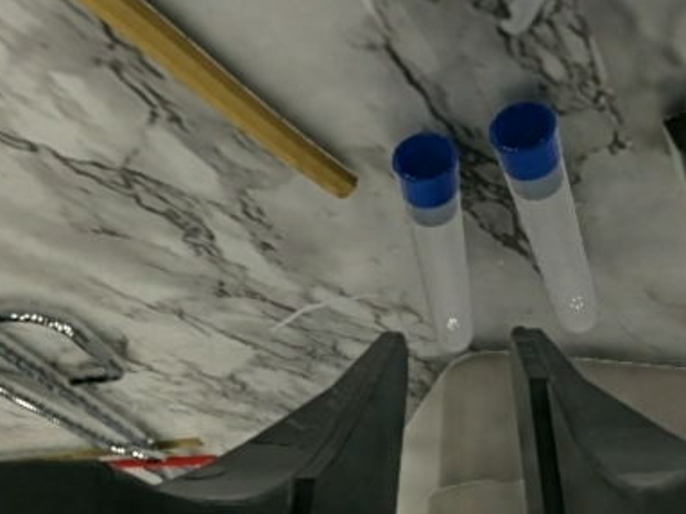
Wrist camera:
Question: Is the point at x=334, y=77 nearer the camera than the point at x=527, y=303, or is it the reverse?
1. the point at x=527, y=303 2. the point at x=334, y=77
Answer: 2

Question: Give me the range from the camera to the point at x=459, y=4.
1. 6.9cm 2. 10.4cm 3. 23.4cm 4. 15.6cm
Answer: 2

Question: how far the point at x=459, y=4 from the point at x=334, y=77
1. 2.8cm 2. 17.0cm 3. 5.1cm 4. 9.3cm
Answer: 1

